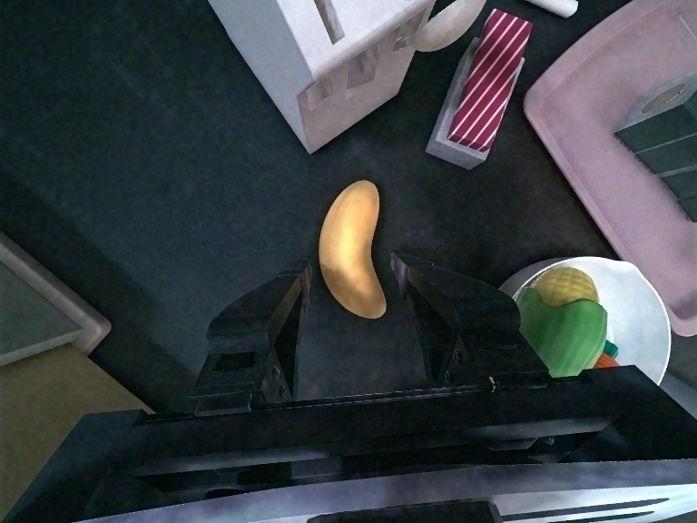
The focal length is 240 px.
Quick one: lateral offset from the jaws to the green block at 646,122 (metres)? right by 0.193
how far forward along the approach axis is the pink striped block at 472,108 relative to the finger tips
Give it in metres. 0.042
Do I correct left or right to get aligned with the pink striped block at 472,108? right
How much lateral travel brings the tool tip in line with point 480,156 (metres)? right by 0.086
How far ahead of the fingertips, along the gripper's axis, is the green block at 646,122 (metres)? 0.044
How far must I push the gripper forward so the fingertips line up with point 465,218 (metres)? 0.032
